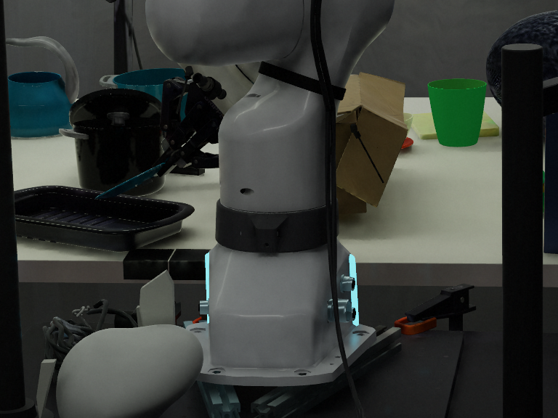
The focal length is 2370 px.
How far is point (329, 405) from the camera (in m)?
2.235
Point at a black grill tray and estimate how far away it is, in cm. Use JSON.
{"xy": [60, 205], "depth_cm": 285.9}
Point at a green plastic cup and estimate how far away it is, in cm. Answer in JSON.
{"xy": [461, 96], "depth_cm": 309.7}
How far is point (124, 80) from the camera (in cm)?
328.4
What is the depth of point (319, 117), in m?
2.238
